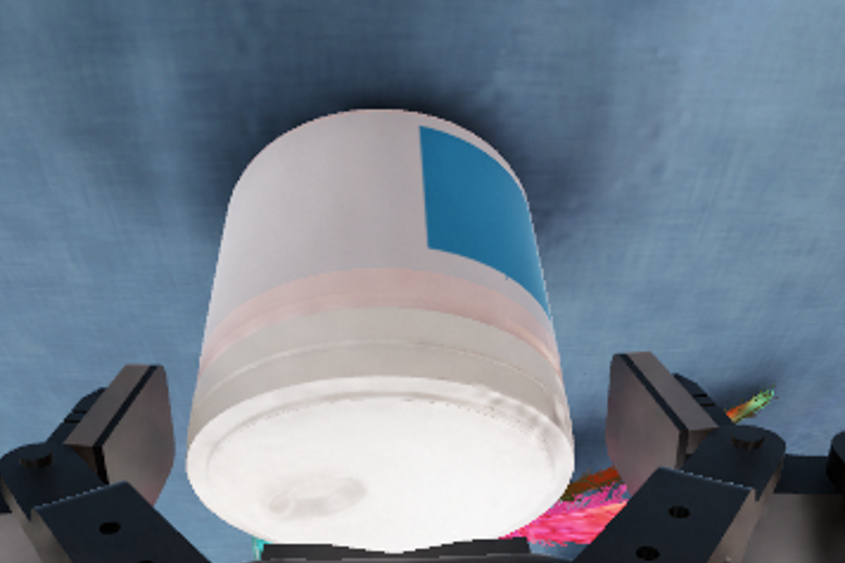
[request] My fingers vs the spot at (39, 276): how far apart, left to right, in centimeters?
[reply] Left by 9.3 centimeters
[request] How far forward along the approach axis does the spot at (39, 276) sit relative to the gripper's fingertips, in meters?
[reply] Approx. 0.048 meters
